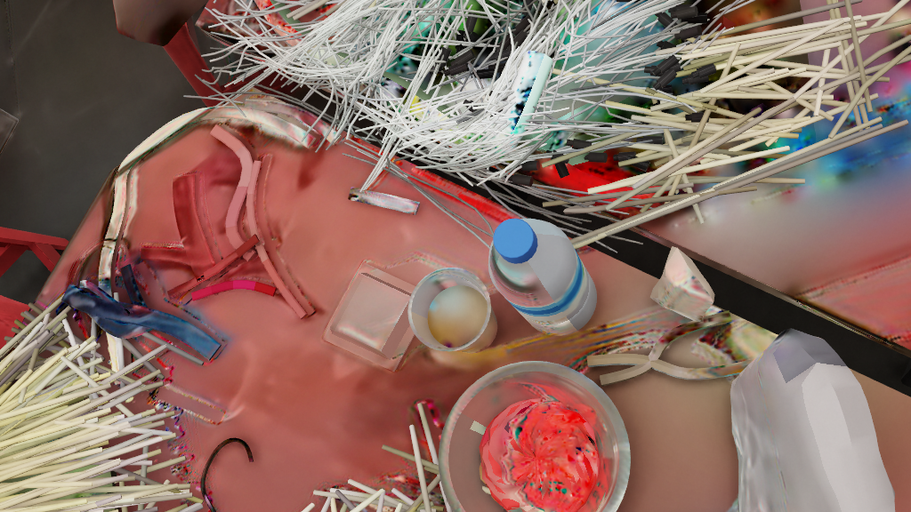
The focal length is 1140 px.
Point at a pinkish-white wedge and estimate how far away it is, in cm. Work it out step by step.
Pixel: (682, 282)
Edge pixels: (662, 274), (714, 297)
Apparent span = sqrt((714 - 662)^2 + (297 - 274)^2) = 57 px
Actual span: about 4.6 cm
Depth = focal length * actual span / apparent span = 1140 * 4.6 / 57 = 92.0 cm
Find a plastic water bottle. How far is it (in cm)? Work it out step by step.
Pixel: (560, 280)
Edge pixels: (511, 304), (577, 253)
Apparent span = sqrt((577 - 511)^2 + (304 - 253)^2) = 83 px
Actual span: about 6.4 cm
Depth = focal length * actual span / apparent span = 1140 * 6.4 / 83 = 87.9 cm
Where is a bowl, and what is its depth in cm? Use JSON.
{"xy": [475, 405], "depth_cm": 98.3}
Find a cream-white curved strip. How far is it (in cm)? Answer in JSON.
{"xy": [293, 131], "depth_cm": 112.2}
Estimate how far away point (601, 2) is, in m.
1.010
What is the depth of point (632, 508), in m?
0.962
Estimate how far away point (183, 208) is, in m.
1.131
